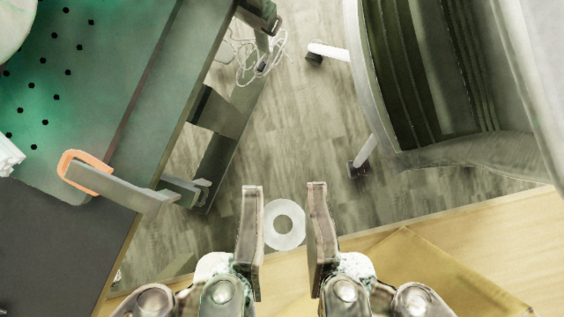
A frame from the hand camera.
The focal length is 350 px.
I'm wondering how far the spot at pixel (x=168, y=44) is from the washer near (x=280, y=204). -> 25.5 cm
I'm wondering how far the spot at pixel (x=63, y=280) is from the spot at pixel (x=352, y=18). -> 63.3 cm
I'm wondering how far the spot at pixel (x=441, y=123) is from the spot at pixel (x=448, y=82). -> 7.0 cm
I'm wondering how far the spot at pixel (x=290, y=134) is from the spot at pixel (x=551, y=4). -> 105.0 cm
What's the distance from my viewpoint to the washer near (x=280, y=204)? -> 14.4 cm
